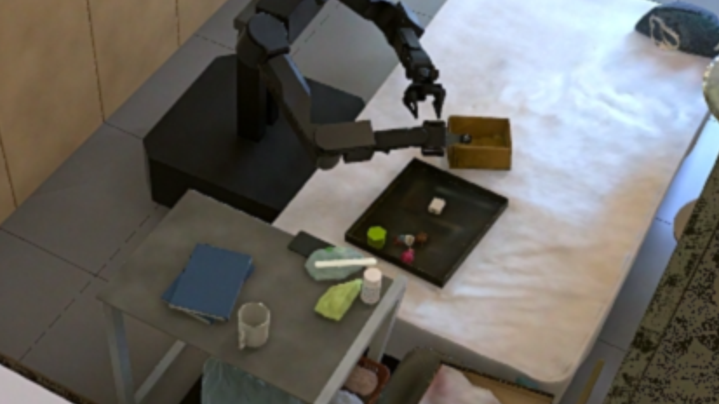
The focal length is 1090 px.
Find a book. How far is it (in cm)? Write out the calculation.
Location: (208, 286)
Edge pixels: (184, 270), (238, 292)
Span in pixels = √((238 - 184)² + (292 - 270)²) = 58 px
Real span ≈ 15.1 cm
Distance = focal length × real span / span in pixels = 1090 × 15.1 / 58 = 283.8 cm
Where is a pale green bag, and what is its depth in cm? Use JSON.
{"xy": [331, 253], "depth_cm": 281.1}
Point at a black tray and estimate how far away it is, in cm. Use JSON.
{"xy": [460, 194], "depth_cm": 327.7}
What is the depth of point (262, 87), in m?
3.429
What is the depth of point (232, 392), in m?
2.760
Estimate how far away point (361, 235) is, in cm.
317.3
